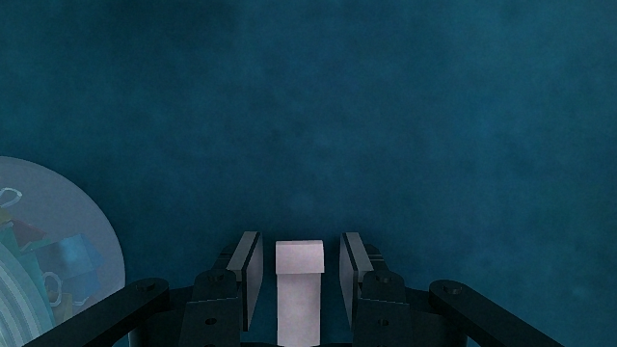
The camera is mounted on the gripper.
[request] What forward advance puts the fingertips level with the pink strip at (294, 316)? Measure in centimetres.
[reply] 0.9 centimetres.
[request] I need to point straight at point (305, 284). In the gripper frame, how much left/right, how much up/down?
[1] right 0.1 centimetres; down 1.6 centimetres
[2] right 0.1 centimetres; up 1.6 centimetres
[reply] 1
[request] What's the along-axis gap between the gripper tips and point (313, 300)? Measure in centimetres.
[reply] 0.9 centimetres.
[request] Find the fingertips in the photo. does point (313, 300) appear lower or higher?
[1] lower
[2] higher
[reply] 1
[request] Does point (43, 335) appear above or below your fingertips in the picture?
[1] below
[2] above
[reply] 1
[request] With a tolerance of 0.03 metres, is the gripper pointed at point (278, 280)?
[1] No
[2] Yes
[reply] 2
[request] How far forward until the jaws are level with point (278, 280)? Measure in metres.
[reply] 0.009 metres.
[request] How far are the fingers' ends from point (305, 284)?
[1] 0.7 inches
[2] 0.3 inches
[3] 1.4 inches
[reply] 1
